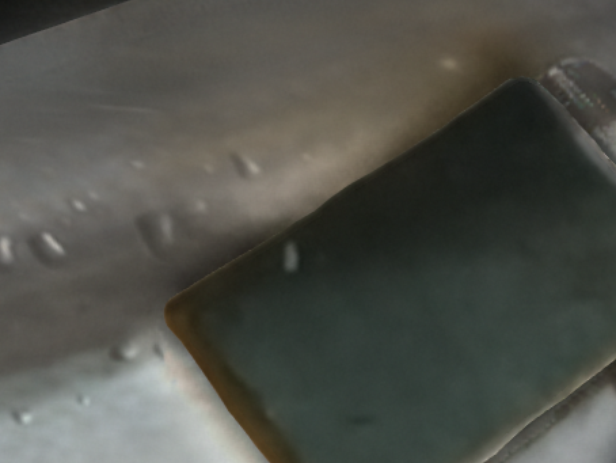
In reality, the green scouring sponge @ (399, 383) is 7.5 cm wide.
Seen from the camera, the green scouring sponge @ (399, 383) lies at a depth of 28.5 cm.
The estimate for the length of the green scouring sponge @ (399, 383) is 11.4 cm.
